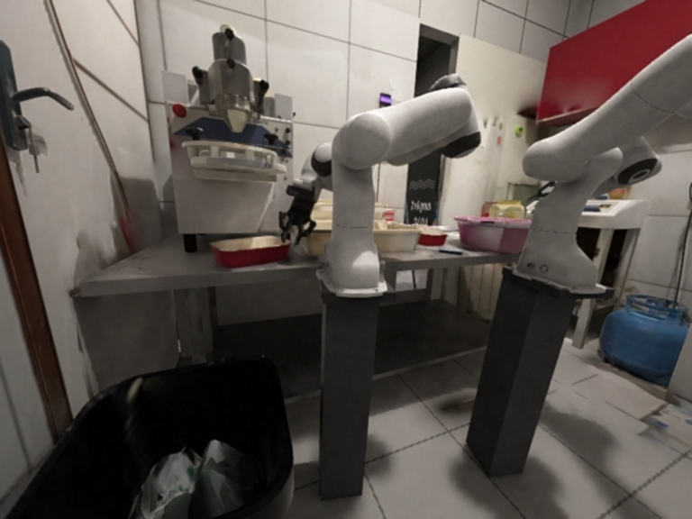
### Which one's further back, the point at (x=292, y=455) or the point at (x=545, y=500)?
point at (x=545, y=500)

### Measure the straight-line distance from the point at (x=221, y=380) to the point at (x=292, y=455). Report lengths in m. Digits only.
0.355

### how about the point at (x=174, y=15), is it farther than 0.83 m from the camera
yes

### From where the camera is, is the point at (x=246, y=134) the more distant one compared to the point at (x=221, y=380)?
yes

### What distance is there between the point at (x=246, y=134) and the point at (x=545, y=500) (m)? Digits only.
1.604

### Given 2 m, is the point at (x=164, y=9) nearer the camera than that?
yes

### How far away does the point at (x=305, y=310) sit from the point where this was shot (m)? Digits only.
1.791

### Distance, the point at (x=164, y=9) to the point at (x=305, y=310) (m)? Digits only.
1.727

